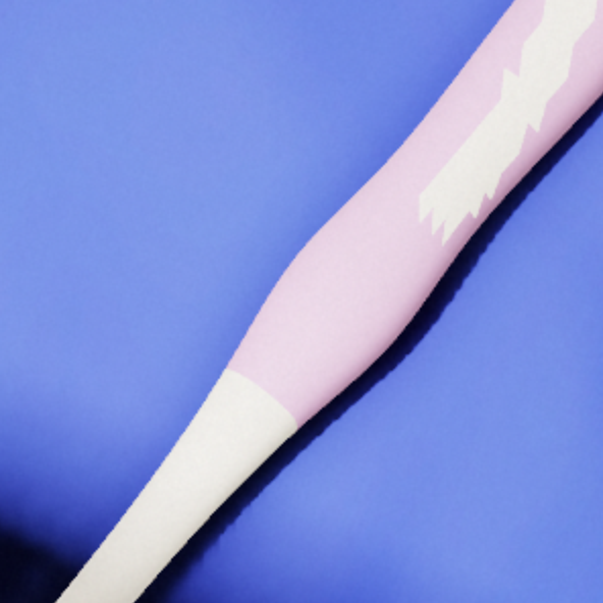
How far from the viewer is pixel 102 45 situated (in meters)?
0.620

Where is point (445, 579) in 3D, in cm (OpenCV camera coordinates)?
(1.7, 3.2, 59.8)

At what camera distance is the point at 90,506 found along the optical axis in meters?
0.601

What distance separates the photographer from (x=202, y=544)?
1.967 ft

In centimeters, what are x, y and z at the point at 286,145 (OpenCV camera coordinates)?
(-0.2, -1.8, 61.6)

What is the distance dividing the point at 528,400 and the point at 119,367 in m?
0.048

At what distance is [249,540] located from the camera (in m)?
0.600

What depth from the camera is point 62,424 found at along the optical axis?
604 millimetres

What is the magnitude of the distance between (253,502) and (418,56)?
0.059 meters

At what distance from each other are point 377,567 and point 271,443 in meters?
0.020

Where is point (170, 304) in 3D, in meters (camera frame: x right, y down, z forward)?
(-0.015, 0.000, 0.609)

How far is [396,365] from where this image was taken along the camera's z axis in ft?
1.992

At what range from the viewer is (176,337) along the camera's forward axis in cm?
60.8

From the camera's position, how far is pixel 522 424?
0.605 m

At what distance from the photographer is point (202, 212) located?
613 millimetres
